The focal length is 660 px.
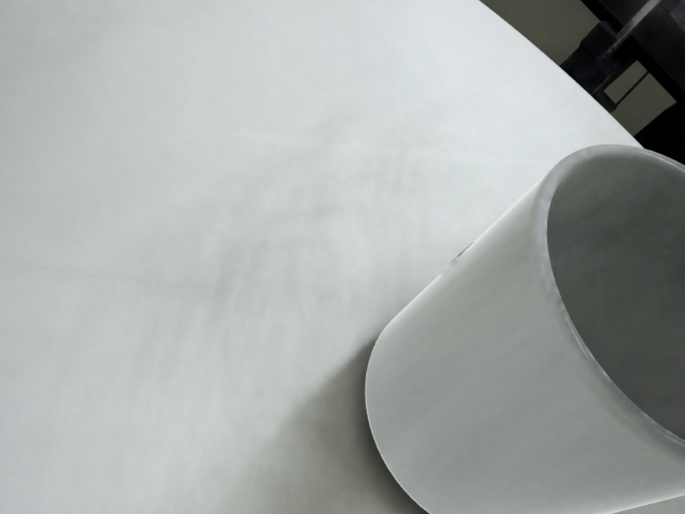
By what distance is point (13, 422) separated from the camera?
0.183 m

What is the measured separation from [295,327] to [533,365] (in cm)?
10.7

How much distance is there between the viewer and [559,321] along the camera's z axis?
13.3 cm

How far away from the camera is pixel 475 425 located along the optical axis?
163 millimetres

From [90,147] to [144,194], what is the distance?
2.6 cm

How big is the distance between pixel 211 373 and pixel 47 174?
88mm

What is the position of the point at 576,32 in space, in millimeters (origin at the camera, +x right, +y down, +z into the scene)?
(671, -643, 1903)

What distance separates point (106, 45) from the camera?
259 mm

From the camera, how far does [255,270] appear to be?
0.237 meters

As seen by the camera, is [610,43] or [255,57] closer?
[255,57]

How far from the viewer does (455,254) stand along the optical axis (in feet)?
0.915

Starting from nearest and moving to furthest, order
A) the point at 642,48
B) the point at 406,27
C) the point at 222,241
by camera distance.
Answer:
the point at 222,241 < the point at 406,27 < the point at 642,48

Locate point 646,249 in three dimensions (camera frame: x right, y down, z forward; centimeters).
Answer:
(9.1, -0.2, 19.8)

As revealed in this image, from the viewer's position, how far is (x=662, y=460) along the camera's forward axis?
132mm

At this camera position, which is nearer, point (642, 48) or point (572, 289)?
point (572, 289)

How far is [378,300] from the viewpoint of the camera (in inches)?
9.91

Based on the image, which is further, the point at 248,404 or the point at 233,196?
the point at 233,196

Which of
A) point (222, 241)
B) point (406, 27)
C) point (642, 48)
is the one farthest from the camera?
point (642, 48)

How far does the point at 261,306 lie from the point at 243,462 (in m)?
0.054

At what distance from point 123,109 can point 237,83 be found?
51 millimetres

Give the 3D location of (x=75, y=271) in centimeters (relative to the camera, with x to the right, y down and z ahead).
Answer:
(-8.5, 0.5, 21.1)

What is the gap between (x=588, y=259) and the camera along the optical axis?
21.0 cm

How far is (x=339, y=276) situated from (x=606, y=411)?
132 millimetres
